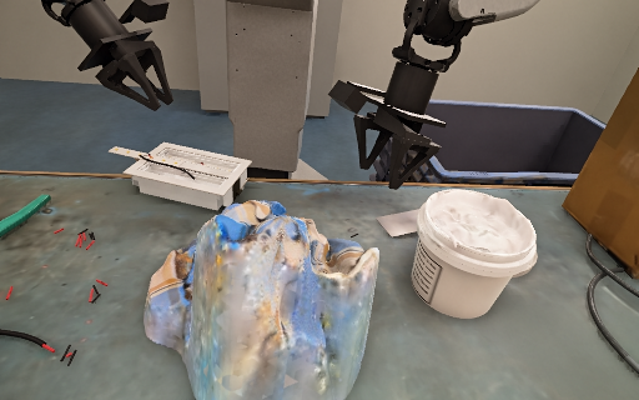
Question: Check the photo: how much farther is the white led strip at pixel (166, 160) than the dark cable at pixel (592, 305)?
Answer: Approximately 4.4 inches.

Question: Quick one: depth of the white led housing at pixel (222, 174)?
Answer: Approximately 22.7 inches.

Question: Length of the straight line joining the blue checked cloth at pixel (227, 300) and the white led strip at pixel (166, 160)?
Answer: Approximately 13.7 inches.

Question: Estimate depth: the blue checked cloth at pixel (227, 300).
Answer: Approximately 12.2 inches.

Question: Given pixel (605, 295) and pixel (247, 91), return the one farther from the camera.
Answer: Pixel (247, 91).

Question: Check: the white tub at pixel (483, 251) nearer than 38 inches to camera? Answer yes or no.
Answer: Yes.

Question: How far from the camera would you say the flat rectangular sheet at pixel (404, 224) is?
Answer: Approximately 22.7 inches.

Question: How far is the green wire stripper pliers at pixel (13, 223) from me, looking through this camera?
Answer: Approximately 19.2 inches.

